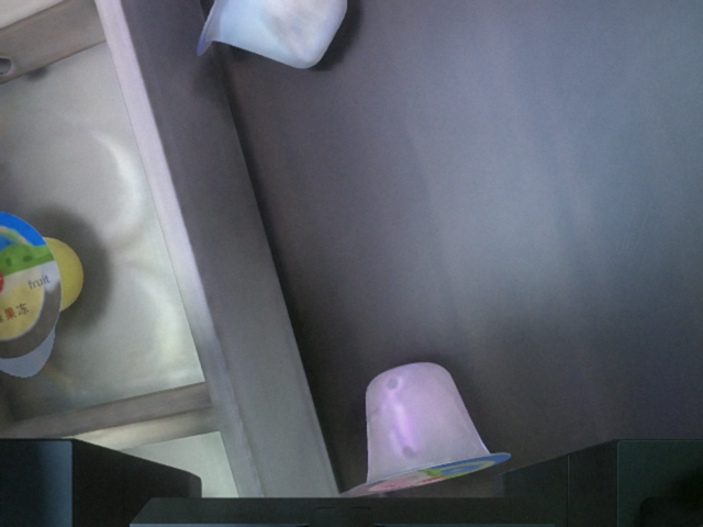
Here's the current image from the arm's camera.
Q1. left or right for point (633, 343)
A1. right

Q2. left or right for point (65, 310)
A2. left

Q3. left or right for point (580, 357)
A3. right

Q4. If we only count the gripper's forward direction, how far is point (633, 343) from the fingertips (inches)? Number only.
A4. 1.6

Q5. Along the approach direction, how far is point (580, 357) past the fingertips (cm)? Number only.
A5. 4.6

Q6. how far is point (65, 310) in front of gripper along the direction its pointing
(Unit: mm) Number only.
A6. 102

